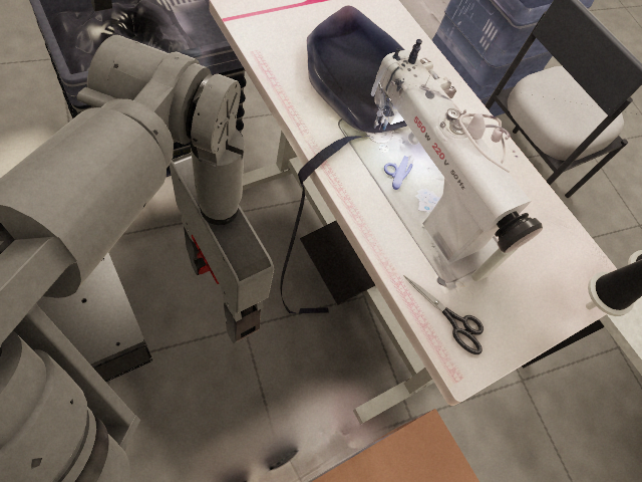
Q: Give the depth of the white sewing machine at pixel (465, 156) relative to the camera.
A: 97.6cm
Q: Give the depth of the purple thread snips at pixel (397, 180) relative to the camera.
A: 118.9cm
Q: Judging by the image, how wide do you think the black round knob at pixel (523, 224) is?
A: 7.4cm
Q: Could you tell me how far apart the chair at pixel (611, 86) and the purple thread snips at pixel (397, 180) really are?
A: 85.0cm
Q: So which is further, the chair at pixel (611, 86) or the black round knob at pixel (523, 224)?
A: the chair
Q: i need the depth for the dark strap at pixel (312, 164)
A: 117.7cm
